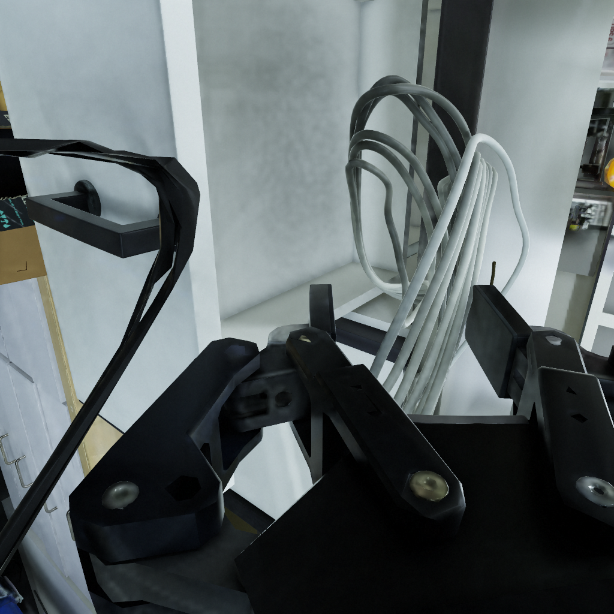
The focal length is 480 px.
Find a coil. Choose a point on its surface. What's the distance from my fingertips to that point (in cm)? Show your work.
Where the fingertips would meet: at (397, 307), depth ≈ 17.2 cm
Coil: at (474, 182), depth ≈ 16.3 cm
Forward = object depth − fingertip depth = 16.3 − 17.2 = -0.9 cm
Right of the fingertips ≈ 2.4 cm
Down from the fingertips ≈ -4.2 cm
Distance = √(forward² + right² + down²) = √((-0.9)² + 2.4² + (-4.2)²) = 4.9 cm
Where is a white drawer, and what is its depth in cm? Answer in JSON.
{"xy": [20, 427], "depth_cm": 129.3}
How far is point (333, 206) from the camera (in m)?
0.52
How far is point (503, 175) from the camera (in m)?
0.41
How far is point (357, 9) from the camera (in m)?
0.47
